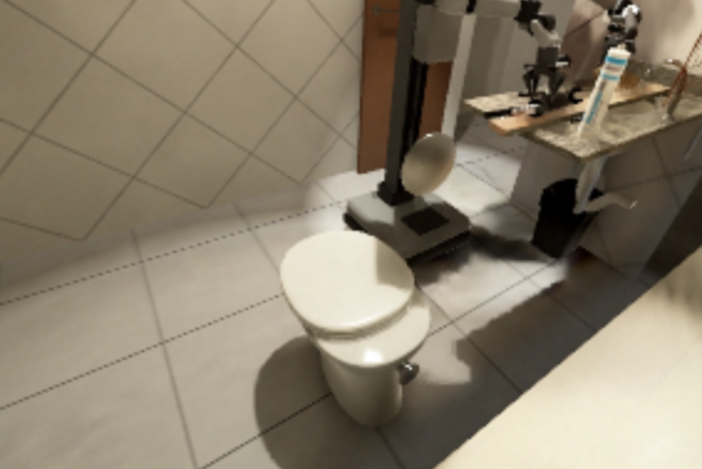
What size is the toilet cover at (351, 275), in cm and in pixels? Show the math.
True size ≈ 38.8 cm
Edges: (290, 307), (396, 253)
Apparent size = √((396 - 290)² + (307 - 253)²) = 119 px
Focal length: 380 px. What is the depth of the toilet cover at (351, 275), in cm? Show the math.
Depth = focal length × true size / apparent size = 380 × 38.8 / 119 = 123.9 cm
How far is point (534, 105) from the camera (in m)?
1.059
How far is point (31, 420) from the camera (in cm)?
116.5
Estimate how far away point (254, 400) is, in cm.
127.2
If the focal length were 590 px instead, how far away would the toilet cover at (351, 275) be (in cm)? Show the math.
Depth = focal length × true size / apparent size = 590 × 38.8 / 119 = 192.4 cm
